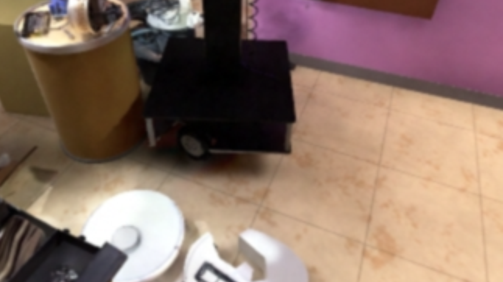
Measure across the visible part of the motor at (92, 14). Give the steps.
Actual span ≈ 15.5 cm
Edges: (67, 8), (116, 20)
Span in the image = √((116 - 67)² + (20 - 8)²) = 50 px
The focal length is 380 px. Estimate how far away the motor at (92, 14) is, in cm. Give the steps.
Depth = focal length × actual span / span in the image = 380 × 15.5 / 50 = 117.8 cm
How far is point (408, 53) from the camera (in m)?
1.976
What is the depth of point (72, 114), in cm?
145.4
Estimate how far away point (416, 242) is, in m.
1.390
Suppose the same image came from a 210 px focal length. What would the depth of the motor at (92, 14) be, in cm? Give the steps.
Depth = focal length × actual span / span in the image = 210 × 15.5 / 50 = 65.1 cm
